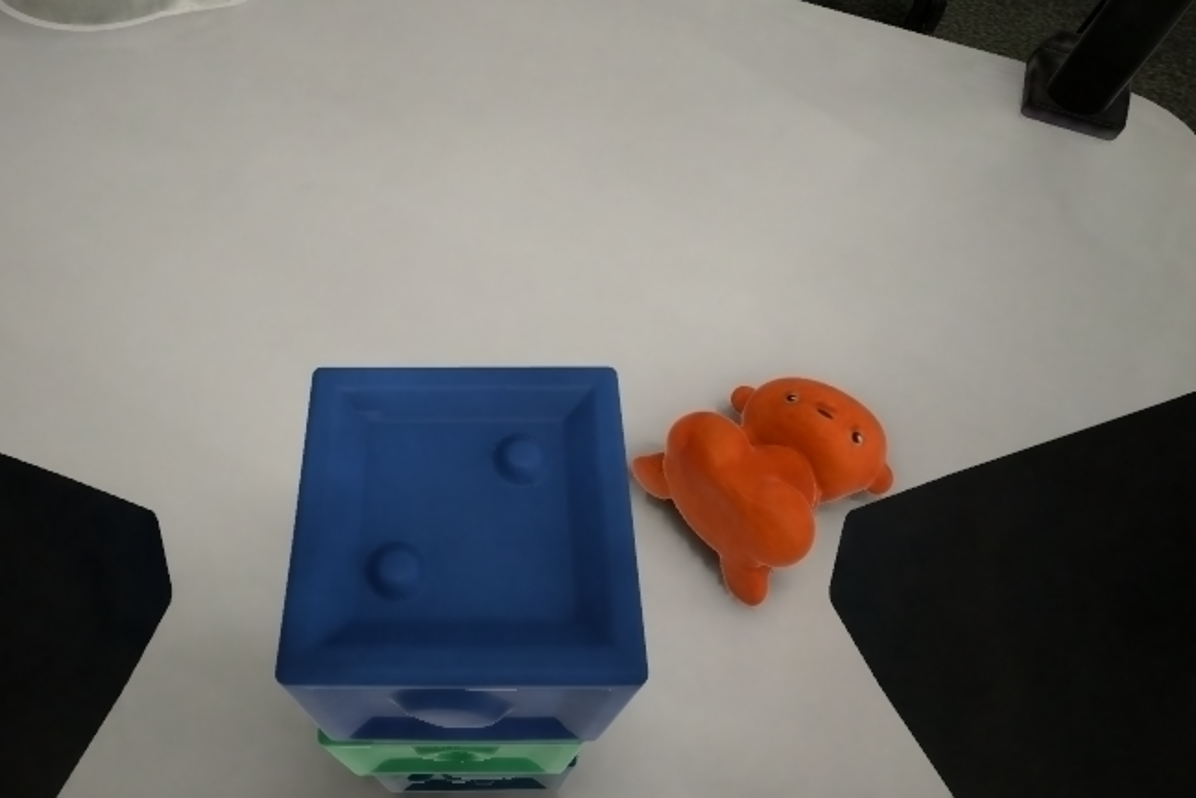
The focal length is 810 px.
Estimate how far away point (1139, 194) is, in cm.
38.6
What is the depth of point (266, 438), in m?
0.32
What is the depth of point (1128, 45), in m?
0.37
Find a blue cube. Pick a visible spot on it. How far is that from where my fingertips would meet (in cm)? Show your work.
Where the fingertips would meet: at (501, 550), depth: about 8.9 cm
Blue cube: at (430, 627), depth: about 12.0 cm
Forward = object depth - fingertip depth = 12.0 - 8.9 = 3.1 cm
Right of the fingertips: about -1.0 cm
Down from the fingertips: about 1.7 cm
Distance = sqrt(forward^2 + right^2 + down^2) = sqrt(3.1^2 + (-1.0)^2 + 1.7^2) = 3.7 cm
